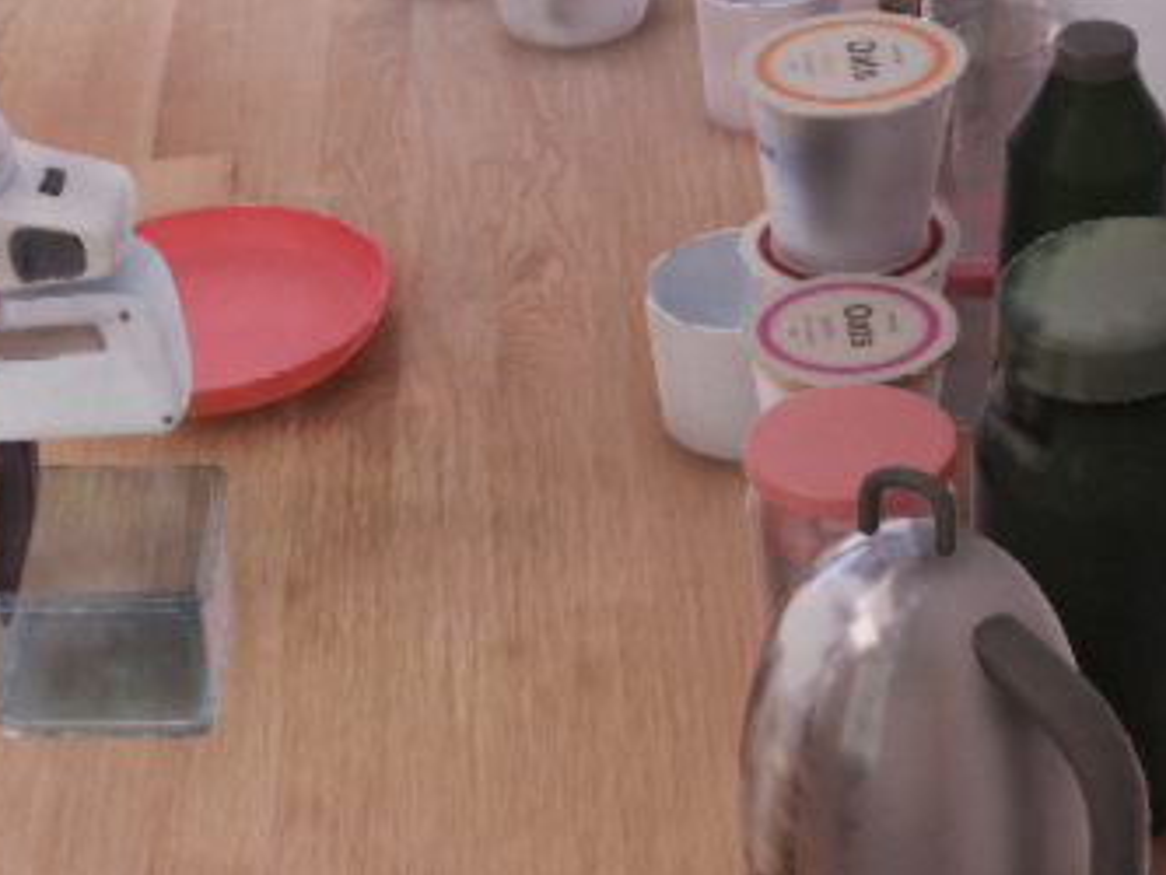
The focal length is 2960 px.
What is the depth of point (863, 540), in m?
0.989
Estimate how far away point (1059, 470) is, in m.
1.065
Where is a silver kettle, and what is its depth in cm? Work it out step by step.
Pixel: (996, 789)
Edge pixels: (736, 771), (1141, 771)
Size in pixels = 1141 - 736 = 405 px
True size ~ 13.9 cm
Depth = focal length * true size / size in pixels = 2960 * 13.9 / 405 = 101.6 cm
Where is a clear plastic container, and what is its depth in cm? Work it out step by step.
Pixel: (145, 551)
Edge pixels: (98, 465), (98, 737)
Size in pixels = 737 - 465 = 272 px
True size ~ 12.7 cm
Depth = focal length * true size / size in pixels = 2960 * 12.7 / 272 = 138.2 cm
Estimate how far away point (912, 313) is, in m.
1.183
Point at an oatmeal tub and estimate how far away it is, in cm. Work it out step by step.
Pixel: (821, 138)
Edge pixels: (756, 149), (945, 136)
Size in pixels = sqrt((945 - 756)**2 + (149 - 136)**2) = 189 px
True size ~ 7.6 cm
Depth = focal length * true size / size in pixels = 2960 * 7.6 / 189 = 119.0 cm
